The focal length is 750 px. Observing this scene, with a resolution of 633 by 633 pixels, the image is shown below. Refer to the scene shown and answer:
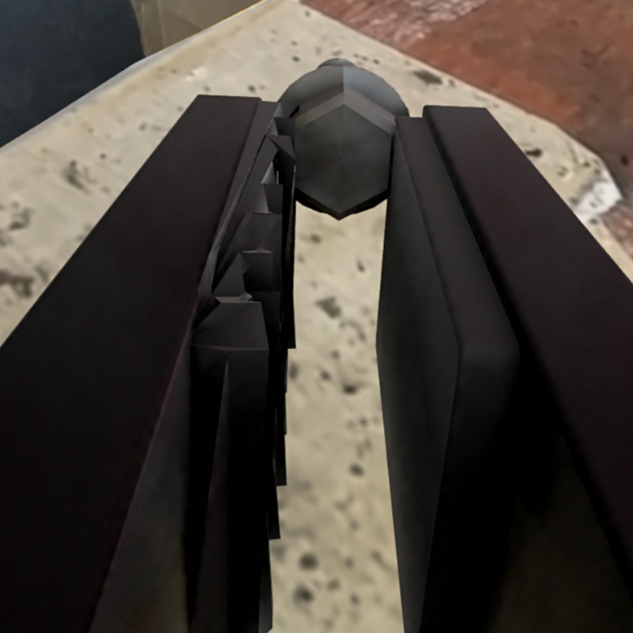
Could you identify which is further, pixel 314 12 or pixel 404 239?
pixel 314 12

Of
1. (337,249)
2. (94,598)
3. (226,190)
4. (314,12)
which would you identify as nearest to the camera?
(94,598)

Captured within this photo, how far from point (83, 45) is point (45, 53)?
0.205ft

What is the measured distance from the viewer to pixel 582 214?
17.3 centimetres

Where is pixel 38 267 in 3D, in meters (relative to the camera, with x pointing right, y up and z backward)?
(-0.058, 0.010, -0.159)

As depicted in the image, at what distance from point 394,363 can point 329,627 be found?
0.066 m

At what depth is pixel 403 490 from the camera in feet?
0.185

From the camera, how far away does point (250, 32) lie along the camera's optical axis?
0.703 feet

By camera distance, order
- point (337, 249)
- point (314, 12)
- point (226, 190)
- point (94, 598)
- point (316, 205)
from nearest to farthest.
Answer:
point (94, 598), point (226, 190), point (316, 205), point (337, 249), point (314, 12)

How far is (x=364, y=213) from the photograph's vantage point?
17.1cm

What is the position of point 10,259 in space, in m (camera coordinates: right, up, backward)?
(-0.064, 0.012, -0.160)

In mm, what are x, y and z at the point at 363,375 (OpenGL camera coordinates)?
(9, -11, -144)

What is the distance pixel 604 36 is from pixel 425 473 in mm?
209

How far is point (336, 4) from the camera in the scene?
22.4 cm

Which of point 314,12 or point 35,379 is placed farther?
point 314,12

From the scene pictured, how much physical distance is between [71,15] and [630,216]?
1.053m

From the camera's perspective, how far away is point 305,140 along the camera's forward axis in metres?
0.074

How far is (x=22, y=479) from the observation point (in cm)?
2.6

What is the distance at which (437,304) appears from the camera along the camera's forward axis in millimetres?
44

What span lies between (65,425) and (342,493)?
105 mm

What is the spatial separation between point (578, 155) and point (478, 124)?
12.8cm

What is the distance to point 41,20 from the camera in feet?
3.376
